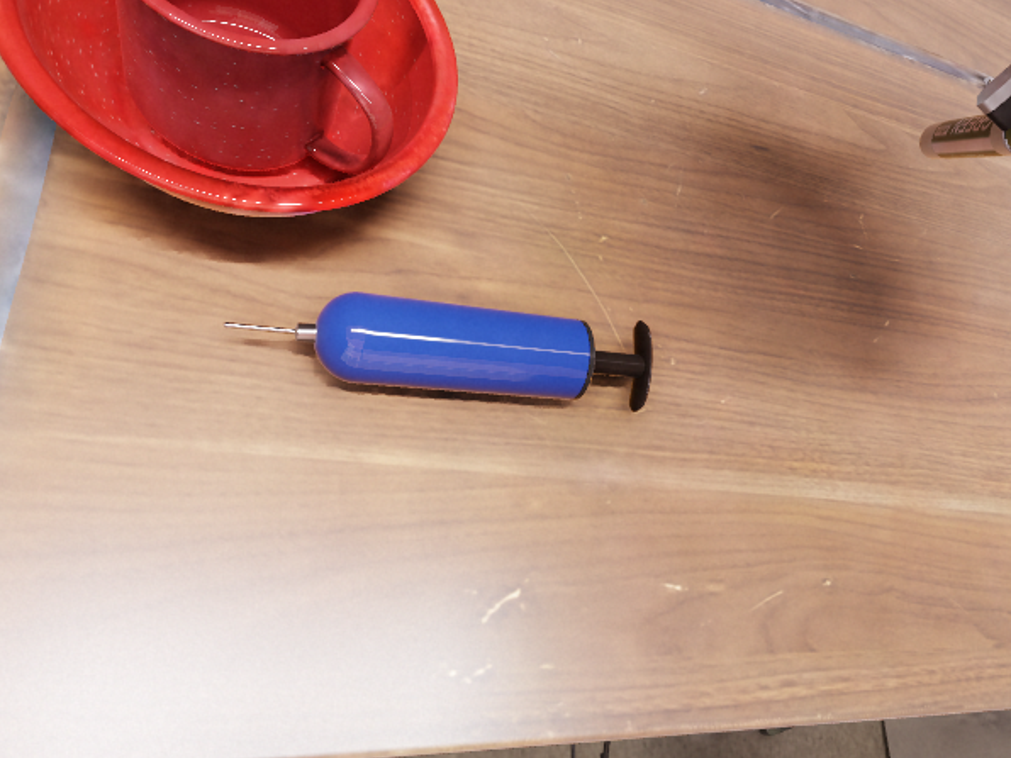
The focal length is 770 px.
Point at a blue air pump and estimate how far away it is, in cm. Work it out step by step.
Position in the image: (509, 339)
Endpoints: (315, 333), (652, 367)
Span in the image = √((652 − 315)² + (367 − 333)²) = 339 px
Actual span ≈ 14.8 cm
Depth = focal length × actual span / span in the image = 770 × 14.8 / 339 = 33.6 cm
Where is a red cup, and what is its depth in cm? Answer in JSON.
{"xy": [211, 46], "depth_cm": 25.6}
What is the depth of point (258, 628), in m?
0.272
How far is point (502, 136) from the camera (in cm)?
39.2
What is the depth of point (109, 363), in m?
0.279
